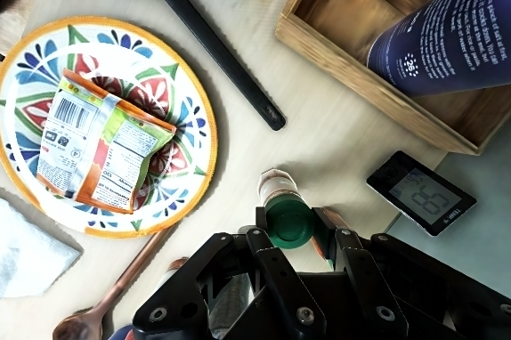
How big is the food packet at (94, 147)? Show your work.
Physical size: about 13.3 cm
Edges: (67, 198), (121, 98)
Apparent size = sqrt((121 - 67)^2 + (198 - 98)^2) = 114 px
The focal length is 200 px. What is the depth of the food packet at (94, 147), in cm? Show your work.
Distance = focal length * physical size / apparent size = 200 * 13.3 / 114 = 23.3 cm
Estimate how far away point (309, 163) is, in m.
0.27
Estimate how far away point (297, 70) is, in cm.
24.7
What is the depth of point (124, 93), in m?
0.24
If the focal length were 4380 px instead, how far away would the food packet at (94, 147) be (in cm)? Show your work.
Distance = focal length * physical size / apparent size = 4380 * 13.3 / 114 = 511.0 cm
